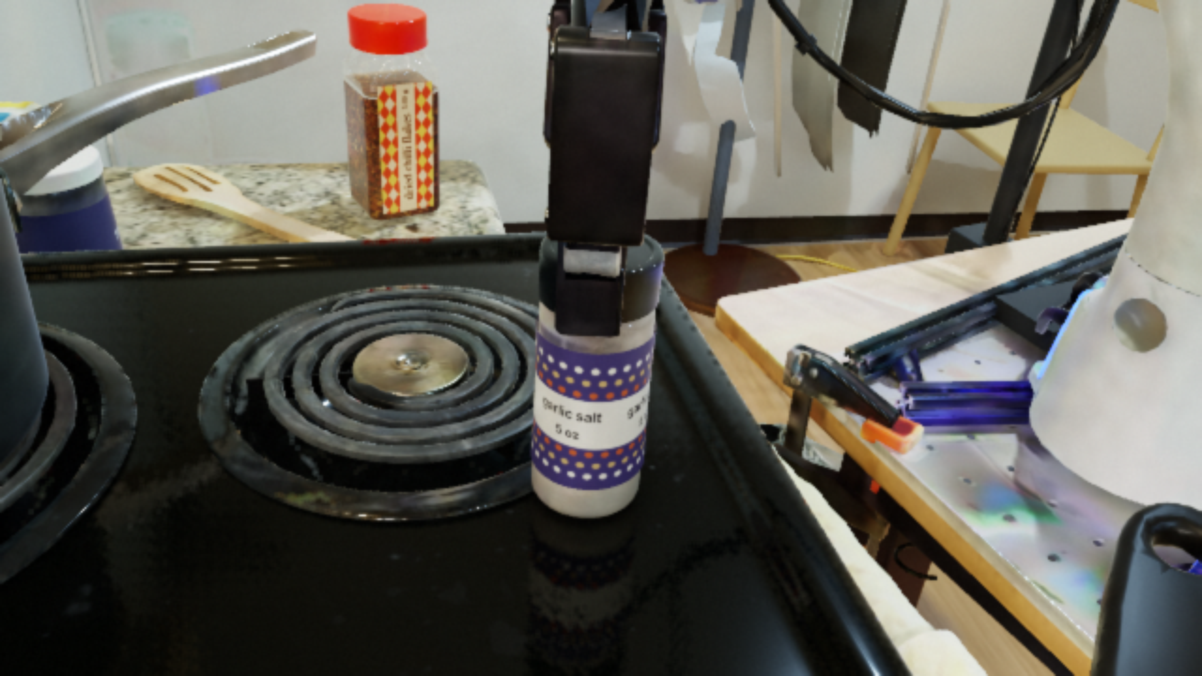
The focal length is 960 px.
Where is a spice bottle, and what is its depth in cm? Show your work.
Location: (596, 477)
Edges: (533, 408), (646, 415)
Apparent size = √((646 - 533)² + (415 - 408)²) = 113 px
Actual size ≈ 4.3 cm
Depth = focal length × actual size / apparent size = 960 × 4.3 / 113 = 36.5 cm
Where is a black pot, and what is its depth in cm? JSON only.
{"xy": [19, 147], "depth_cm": 39.5}
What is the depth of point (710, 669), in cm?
32.4
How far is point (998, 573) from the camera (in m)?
0.63
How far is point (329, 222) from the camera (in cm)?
71.8
